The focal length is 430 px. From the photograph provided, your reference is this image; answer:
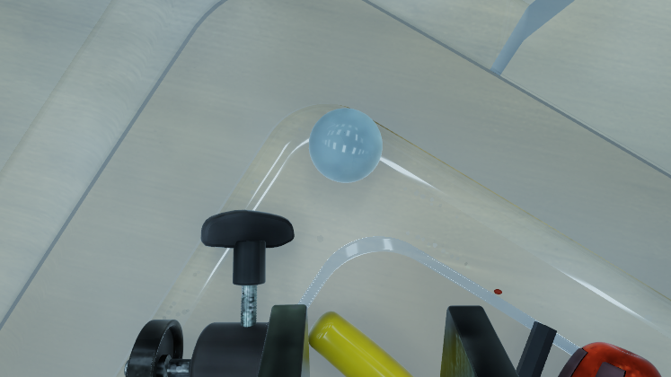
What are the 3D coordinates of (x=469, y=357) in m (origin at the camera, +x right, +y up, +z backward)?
(0.023, -0.030, -0.076)

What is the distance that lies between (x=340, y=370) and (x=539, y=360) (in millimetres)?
64

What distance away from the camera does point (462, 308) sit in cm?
8.8

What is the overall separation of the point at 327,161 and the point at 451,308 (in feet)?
0.20

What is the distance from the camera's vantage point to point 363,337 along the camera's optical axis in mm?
142

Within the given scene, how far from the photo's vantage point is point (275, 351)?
7.7 centimetres

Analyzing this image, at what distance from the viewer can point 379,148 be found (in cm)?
13.5

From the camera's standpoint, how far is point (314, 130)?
13.5 centimetres

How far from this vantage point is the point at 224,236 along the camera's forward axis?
13.9 centimetres

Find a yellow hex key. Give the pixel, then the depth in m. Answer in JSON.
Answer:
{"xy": [357, 361], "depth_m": 0.138}

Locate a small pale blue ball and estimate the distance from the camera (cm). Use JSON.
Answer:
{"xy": [339, 137], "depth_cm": 12.9}

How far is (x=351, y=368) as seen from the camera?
138 mm

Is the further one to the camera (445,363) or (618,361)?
(618,361)

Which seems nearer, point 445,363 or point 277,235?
point 445,363

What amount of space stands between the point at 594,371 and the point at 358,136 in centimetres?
10.0

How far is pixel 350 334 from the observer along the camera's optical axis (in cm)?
13.9

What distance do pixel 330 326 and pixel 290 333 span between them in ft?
0.20

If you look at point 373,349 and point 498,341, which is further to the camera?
point 373,349

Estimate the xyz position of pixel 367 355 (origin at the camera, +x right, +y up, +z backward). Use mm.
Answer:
(10, -53, -139)
